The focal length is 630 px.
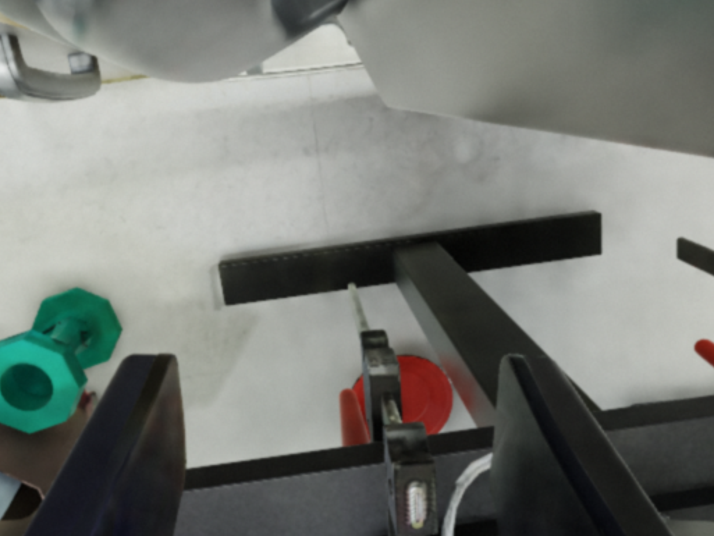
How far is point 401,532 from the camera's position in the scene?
0.257m

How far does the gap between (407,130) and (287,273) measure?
0.931 ft

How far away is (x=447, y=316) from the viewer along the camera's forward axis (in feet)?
2.201

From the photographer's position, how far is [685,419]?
31.1cm

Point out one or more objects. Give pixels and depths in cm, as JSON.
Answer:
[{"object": "green stand", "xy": [16, 375], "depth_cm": 82.7}]

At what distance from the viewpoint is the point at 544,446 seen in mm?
67

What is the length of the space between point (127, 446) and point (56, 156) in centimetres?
97.1

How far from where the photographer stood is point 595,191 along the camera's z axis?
1.018 m

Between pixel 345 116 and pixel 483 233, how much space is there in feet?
0.903

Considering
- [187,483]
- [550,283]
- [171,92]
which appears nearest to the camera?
[187,483]

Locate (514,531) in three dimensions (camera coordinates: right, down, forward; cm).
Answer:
(1.8, 3.1, 7.5)

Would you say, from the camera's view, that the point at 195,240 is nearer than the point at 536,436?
No

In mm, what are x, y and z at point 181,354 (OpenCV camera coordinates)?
(-287, 141, 1019)

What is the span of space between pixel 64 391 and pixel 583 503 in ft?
2.776

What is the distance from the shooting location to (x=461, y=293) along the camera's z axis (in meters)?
0.736

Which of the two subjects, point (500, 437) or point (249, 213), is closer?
point (500, 437)

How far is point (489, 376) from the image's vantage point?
0.532 m

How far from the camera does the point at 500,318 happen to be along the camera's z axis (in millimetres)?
650
